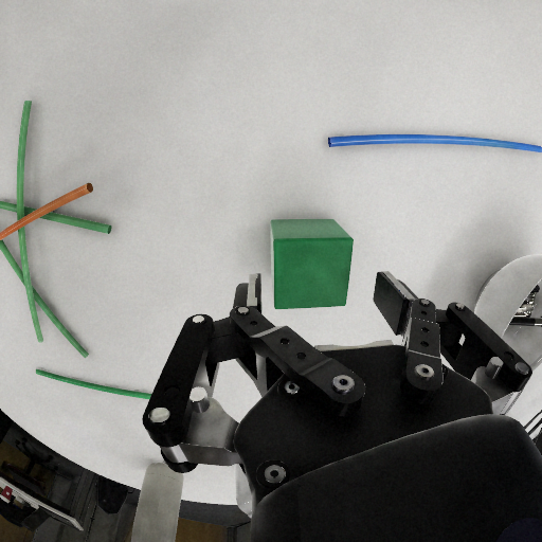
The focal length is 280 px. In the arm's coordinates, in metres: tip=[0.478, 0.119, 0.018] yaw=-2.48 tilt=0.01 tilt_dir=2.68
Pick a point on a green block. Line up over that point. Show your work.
Green block: at (318, 264)
Where the gripper would land: (315, 278)
Offset right in the image ≈ 0.001 m
Offset up in the image ≈ 0.011 m
Image right, in the arm's axes = (cos(yaw), sin(yaw)) = (cos(-2.48), sin(-2.48)) = (-0.789, -0.614)
Image up, in the arm's axes = (-sin(yaw), cos(yaw)) = (0.614, -0.789)
Move = offset right × image right + offset up × image up = 0.001 × (-0.789, -0.614) + 0.011 × (0.614, -0.789) = (0.006, -0.009) m
Goal = tip + move = (0.478, 0.119) + (0.006, -0.009) = (0.484, 0.110) m
Distance to move = √(0.006² + (-0.009)²) = 0.011 m
Lined up before the move (within 0.02 m)? 0.011 < 0.02, so yes
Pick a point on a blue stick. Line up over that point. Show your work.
Blue stick: at (419, 138)
Where the gripper would land: (315, 278)
Offset right in the image ≈ 0.089 m
Offset up in the image ≈ 0.096 m
Image right, in the arm's axes = (cos(yaw), sin(yaw)) = (cos(-2.48), sin(-2.48)) = (-0.789, -0.614)
Image up, in the arm's axes = (-sin(yaw), cos(yaw)) = (0.614, -0.789)
Move = offset right × image right + offset up × image up = 0.089 × (-0.789, -0.614) + 0.096 × (0.614, -0.789) = (-0.011, -0.130) m
Goal = tip + move = (0.478, 0.119) + (-0.011, -0.130) = (0.467, -0.011) m
Distance to move = √((-0.011)² + (-0.130)²) = 0.130 m
Lined up before the move (within 0.02 m)? 0.130 ≥ 0.02, so no
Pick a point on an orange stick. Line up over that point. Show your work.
Orange stick: at (34, 215)
Where the gripper would land: (315, 278)
Offset right in the image ≈ -0.222 m
Offset up in the image ≈ 0.053 m
Image right, in the arm's axes = (cos(yaw), sin(yaw)) = (cos(-2.48), sin(-2.48)) = (-0.789, -0.614)
Image up, in the arm's axes = (-sin(yaw), cos(yaw)) = (0.614, -0.789)
Move = offset right × image right + offset up × image up = -0.222 × (-0.789, -0.614) + 0.053 × (0.614, -0.789) = (0.208, 0.094) m
Goal = tip + move = (0.478, 0.119) + (0.208, 0.094) = (0.686, 0.213) m
Distance to move = √(0.208² + 0.094²) = 0.228 m
Lined up before the move (within 0.02 m)? 0.228 ≥ 0.02, so no
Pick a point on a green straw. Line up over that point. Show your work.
Green straw: at (83, 351)
Where the gripper would land: (315, 278)
Offset right in the image ≈ -0.238 m
Offset up in the image ≈ -0.106 m
Image right, in the arm's axes = (cos(yaw), sin(yaw)) = (cos(-2.48), sin(-2.48)) = (-0.789, -0.614)
Image up, in the arm's axes = (-sin(yaw), cos(yaw)) = (0.614, -0.789)
Move = offset right × image right + offset up × image up = -0.238 × (-0.789, -0.614) + (-0.106) × (0.614, -0.789) = (0.123, 0.230) m
Goal = tip + move = (0.478, 0.119) + (0.123, 0.230) = (0.601, 0.349) m
Distance to move = √(0.123² + 0.230²) = 0.261 m
Lined up before the move (within 0.02 m)? 0.261 ≥ 0.02, so no
